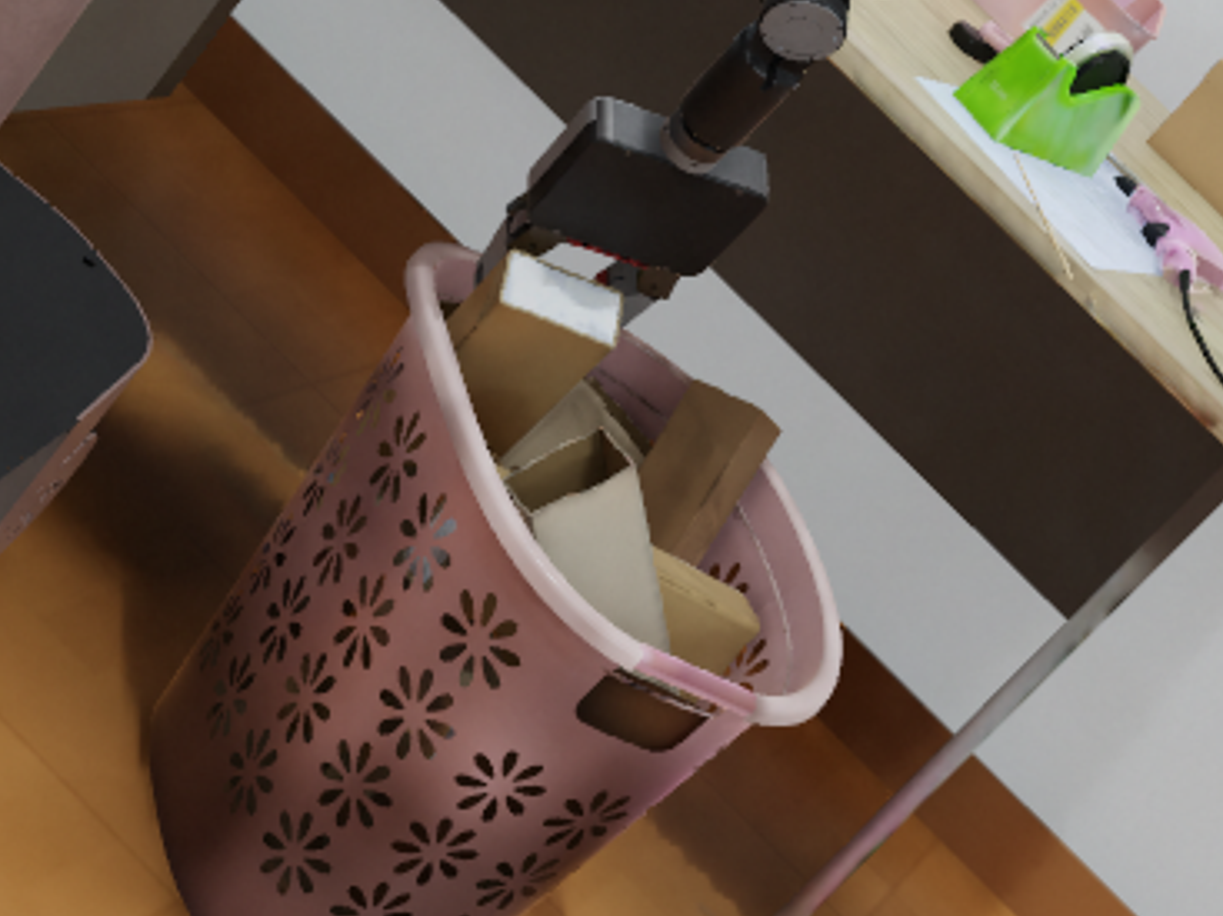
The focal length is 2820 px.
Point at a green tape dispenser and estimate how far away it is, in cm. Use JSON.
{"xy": [1044, 91], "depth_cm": 226.8}
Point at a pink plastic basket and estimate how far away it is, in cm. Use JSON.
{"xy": [244, 911], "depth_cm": 212.9}
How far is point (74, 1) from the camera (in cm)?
191.6
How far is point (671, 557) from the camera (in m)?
2.177
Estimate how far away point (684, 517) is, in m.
2.261
